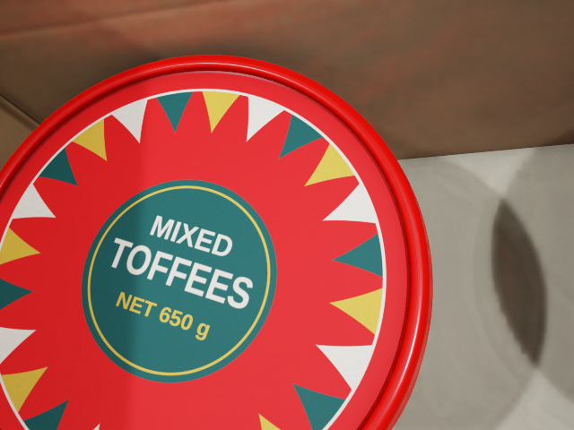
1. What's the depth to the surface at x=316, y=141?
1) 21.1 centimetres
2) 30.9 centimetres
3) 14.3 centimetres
2
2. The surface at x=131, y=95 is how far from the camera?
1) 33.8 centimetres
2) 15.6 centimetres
1
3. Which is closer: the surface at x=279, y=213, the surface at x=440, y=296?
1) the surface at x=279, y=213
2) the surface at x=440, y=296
1
